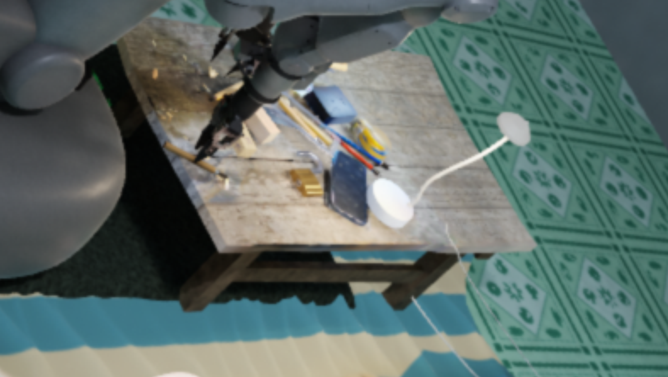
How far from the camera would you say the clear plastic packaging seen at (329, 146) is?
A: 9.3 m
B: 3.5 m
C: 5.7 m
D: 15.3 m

B

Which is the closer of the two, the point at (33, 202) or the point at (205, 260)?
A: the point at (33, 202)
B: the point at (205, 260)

A

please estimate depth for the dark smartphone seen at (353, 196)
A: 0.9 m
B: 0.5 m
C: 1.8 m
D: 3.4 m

D

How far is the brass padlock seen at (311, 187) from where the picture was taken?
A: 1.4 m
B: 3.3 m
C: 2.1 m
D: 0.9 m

B

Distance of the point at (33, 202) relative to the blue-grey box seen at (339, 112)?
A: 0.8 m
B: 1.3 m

A

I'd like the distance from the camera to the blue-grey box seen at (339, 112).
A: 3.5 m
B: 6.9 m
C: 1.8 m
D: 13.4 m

A

